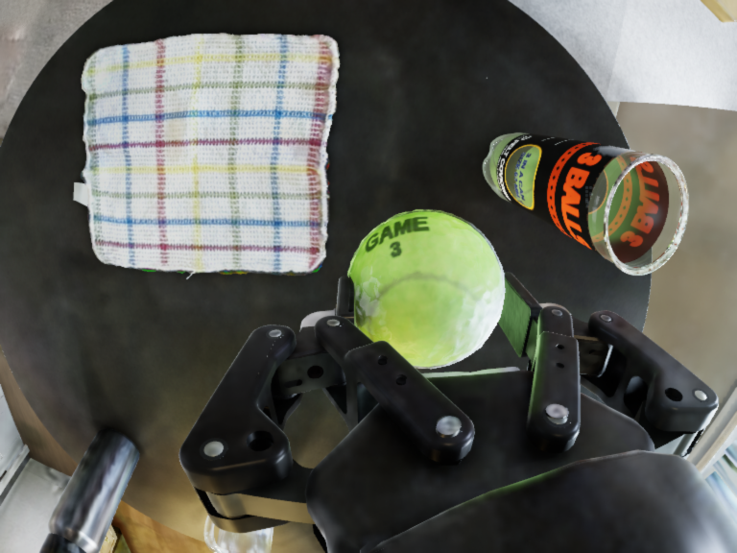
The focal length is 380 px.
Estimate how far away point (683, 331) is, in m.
0.663
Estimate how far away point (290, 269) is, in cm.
41.1
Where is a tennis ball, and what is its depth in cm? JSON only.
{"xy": [442, 307], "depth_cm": 13.2}
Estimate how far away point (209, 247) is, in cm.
39.4
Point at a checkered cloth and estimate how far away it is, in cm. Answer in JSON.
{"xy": [192, 167], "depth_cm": 35.5}
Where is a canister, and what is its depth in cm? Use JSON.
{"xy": [571, 181], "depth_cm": 21.4}
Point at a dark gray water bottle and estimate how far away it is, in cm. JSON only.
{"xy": [105, 478], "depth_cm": 41.4}
